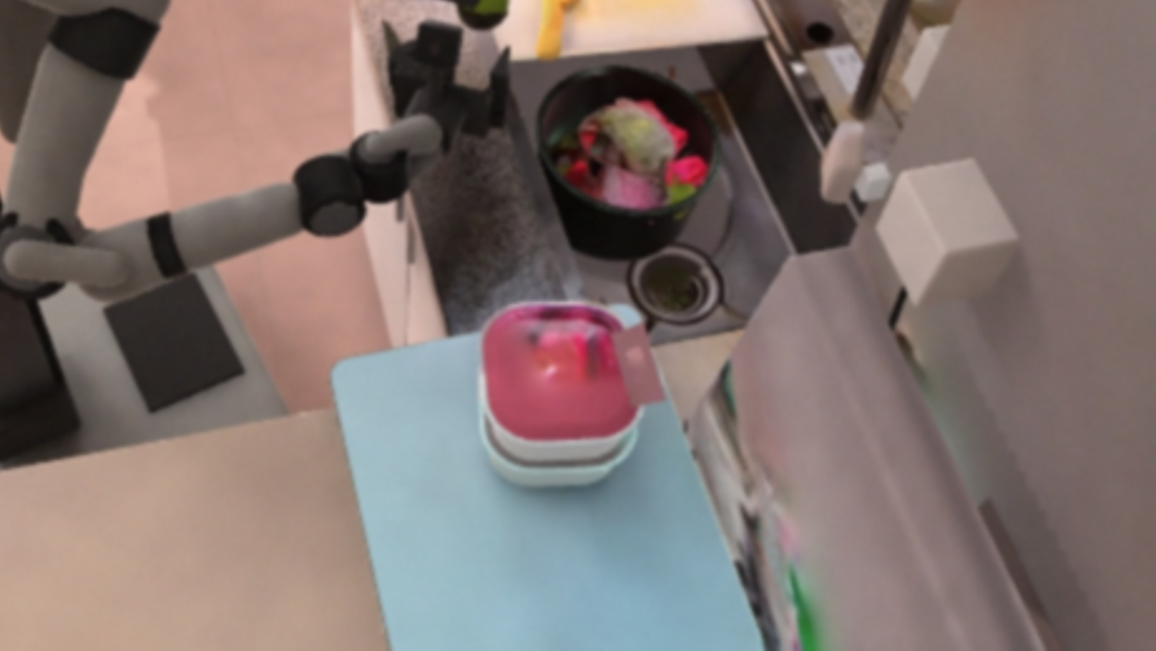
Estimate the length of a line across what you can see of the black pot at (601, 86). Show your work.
Real size ≈ 24.7 cm
Edges: (599, 65), (665, 248)
Apparent size = sqrt((665 - 599)^2 + (248 - 65)^2) = 195 px
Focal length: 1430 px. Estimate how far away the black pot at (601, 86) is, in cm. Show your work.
Depth = focal length * real size / apparent size = 1430 * 24.7 / 195 = 181.1 cm
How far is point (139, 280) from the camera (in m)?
1.350
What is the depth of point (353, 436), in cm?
125.9
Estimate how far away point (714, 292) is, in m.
1.808
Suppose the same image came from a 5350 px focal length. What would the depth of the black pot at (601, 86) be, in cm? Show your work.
Depth = focal length * real size / apparent size = 5350 * 24.7 / 195 = 677.7 cm
